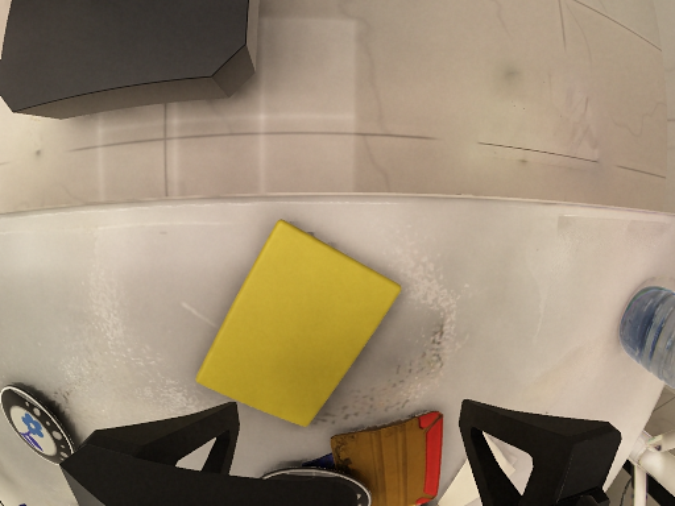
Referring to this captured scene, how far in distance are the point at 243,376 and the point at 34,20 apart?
0.877 meters

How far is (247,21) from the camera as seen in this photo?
20.83 inches

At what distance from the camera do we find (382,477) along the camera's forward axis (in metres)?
0.204

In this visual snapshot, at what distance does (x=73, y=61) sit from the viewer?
48.4cm

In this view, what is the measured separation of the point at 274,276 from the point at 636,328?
0.262 metres

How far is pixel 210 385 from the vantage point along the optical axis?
0.555 ft

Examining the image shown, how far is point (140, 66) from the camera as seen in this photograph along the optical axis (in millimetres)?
517

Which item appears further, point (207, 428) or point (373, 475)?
point (373, 475)

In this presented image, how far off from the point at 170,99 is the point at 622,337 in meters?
0.886

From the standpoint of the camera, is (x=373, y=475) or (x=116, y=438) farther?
(x=373, y=475)

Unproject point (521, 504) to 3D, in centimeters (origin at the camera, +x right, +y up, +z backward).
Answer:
(5.8, -7.9, -8.0)

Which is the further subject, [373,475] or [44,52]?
[44,52]

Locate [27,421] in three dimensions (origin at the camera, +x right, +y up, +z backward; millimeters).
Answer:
(-213, -115, -153)

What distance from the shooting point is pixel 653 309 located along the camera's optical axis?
184 mm

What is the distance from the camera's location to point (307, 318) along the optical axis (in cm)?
16.7

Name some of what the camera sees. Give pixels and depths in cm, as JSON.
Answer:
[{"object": "yellow rectangular block", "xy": [314, 301], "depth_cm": 16.6}, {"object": "round flower disc", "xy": [41, 419], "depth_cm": 15.3}]

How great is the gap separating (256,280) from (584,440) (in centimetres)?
14.2

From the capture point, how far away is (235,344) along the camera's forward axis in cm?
16.6
